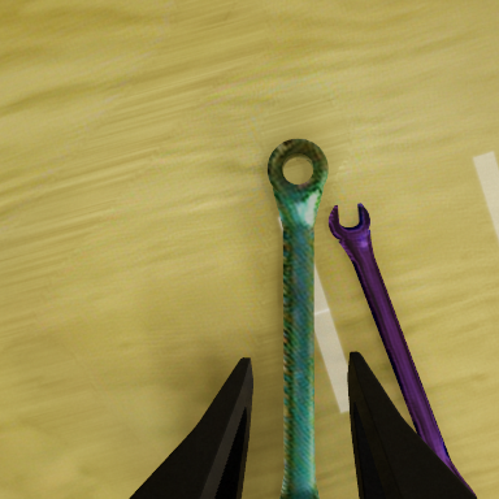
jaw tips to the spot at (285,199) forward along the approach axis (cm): 5.2
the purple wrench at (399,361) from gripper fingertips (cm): 5.0
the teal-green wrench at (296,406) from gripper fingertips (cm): 3.6
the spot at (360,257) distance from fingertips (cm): 5.1
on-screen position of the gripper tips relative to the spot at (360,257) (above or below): below
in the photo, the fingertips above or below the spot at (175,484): above
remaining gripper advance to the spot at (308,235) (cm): 4.6
